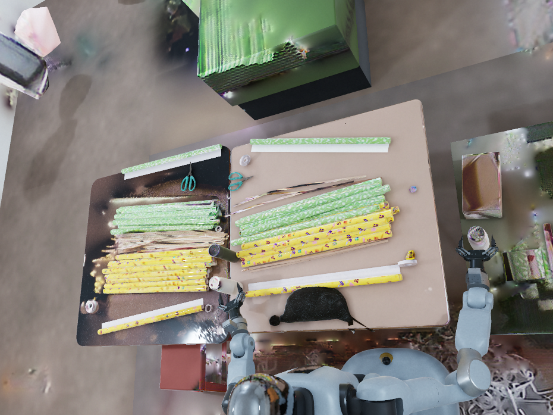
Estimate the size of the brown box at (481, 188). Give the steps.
Physical size ≈ 26.8 cm
Opposite edges: (480, 153), (482, 218)
Apparent size = √((482 − 480)² + (218 − 153)²) = 65 px
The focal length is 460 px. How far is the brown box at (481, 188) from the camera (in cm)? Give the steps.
Depth = focal length × physical size / apparent size = 460 × 26.8 / 65 = 189.7 cm
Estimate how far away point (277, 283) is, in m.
2.10
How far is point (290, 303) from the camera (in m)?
1.99
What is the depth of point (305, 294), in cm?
196.4
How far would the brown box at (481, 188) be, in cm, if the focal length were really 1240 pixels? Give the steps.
Depth = focal length × physical size / apparent size = 1240 × 26.8 / 65 = 511.3 cm
